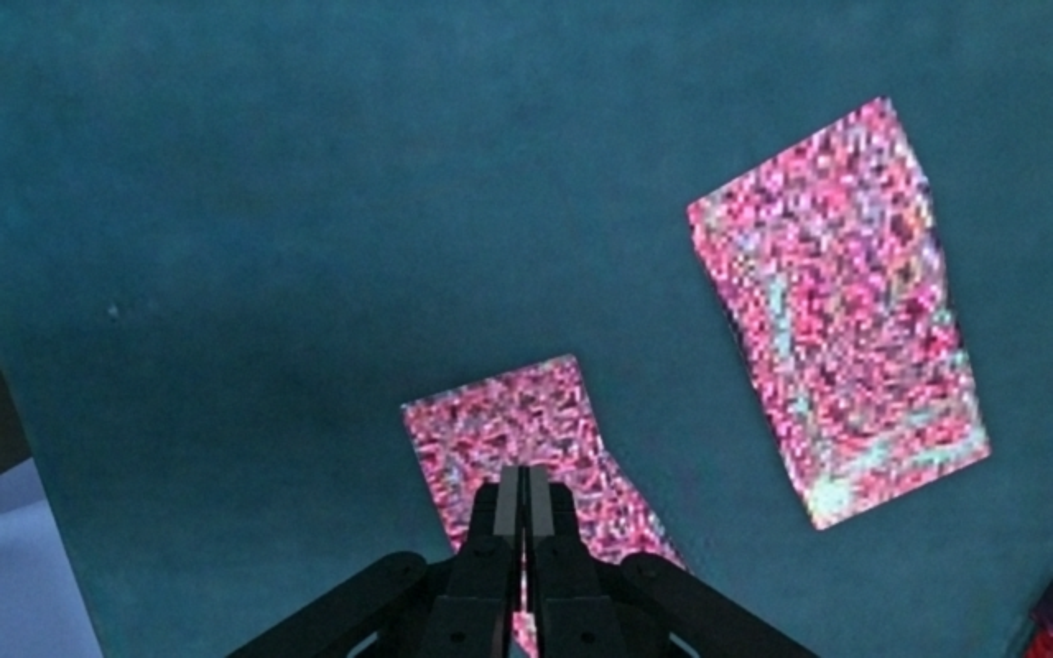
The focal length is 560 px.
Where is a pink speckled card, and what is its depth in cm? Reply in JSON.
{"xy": [449, 451], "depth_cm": 26.7}
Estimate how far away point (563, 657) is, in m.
0.091
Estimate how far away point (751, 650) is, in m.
0.099
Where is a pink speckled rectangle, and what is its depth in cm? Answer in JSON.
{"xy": [834, 352], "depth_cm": 25.5}
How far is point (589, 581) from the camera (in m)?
0.116
